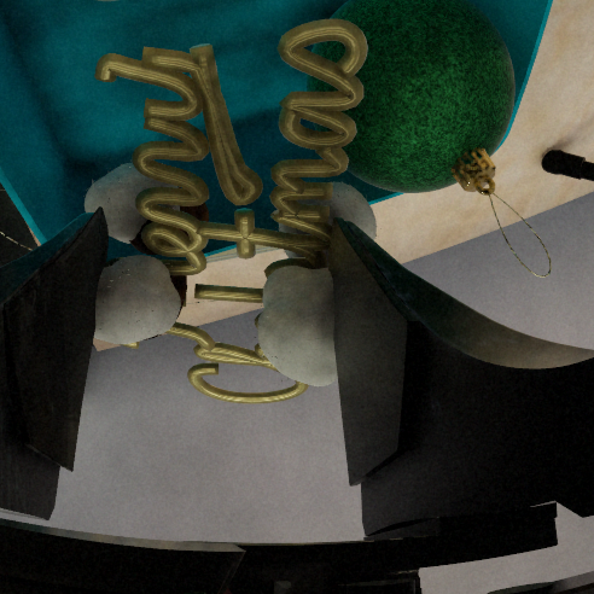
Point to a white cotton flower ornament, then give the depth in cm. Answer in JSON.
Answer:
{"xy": [295, 347], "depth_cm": 14.4}

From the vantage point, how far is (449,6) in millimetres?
156

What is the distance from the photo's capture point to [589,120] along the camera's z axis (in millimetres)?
345

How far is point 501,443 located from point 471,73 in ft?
0.421

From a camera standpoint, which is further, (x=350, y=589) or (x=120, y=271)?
(x=120, y=271)

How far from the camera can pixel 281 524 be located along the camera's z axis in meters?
0.374

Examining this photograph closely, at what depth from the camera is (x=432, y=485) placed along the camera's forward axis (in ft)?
0.276

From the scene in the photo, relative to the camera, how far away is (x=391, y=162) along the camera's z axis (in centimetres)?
17.4

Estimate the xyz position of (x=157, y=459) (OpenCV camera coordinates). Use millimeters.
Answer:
(-96, 120, 390)

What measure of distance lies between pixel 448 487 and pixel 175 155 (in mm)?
95

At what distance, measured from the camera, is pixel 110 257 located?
0.670 ft

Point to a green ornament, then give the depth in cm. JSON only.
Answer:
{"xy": [431, 36], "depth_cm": 15.3}

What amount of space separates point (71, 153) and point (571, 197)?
402mm

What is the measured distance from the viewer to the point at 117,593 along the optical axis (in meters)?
0.031

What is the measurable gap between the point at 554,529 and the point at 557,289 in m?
0.435

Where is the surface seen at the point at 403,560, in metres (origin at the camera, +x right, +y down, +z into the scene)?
(0.017, 0.040, 0.078)

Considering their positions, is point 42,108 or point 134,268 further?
point 42,108

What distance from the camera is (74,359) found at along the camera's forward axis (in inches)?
4.74

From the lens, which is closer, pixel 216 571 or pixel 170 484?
pixel 216 571
